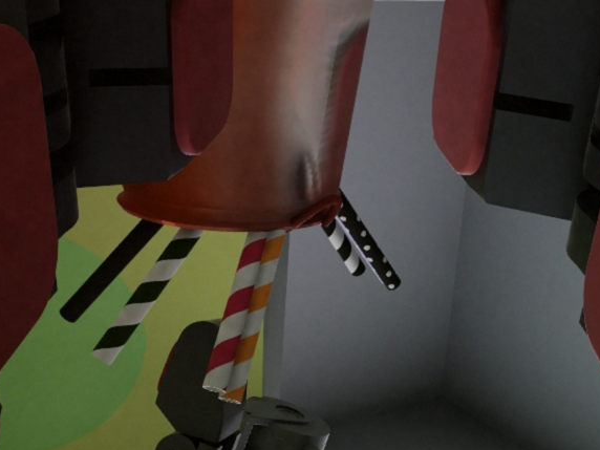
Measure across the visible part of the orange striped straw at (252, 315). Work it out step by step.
Physical span ~ 7.2 cm
Edges: (229, 401), (276, 229)
Span in the image = sqrt((276 - 229)**2 + (401 - 229)**2) = 178 px
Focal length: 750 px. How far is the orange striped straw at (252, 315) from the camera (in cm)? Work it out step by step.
Distance from the camera = focal length * physical span / span in the image = 750 * 7.2 / 178 = 30.3 cm
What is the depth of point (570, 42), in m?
0.12
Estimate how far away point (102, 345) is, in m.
0.30
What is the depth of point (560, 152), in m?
0.13
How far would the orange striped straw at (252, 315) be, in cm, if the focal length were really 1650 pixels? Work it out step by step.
Distance from the camera = focal length * physical span / span in the image = 1650 * 7.2 / 178 = 66.7 cm
